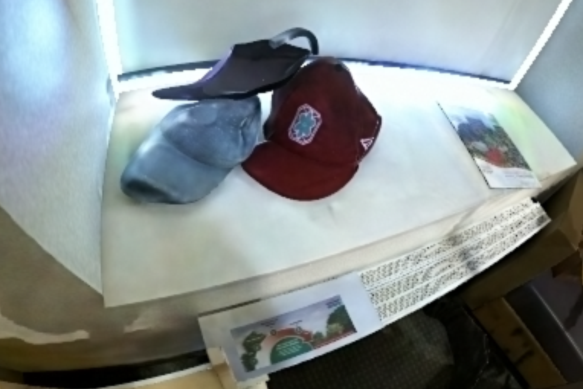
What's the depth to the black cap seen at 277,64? 18.4 inches
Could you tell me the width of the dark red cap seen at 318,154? 7.0 inches
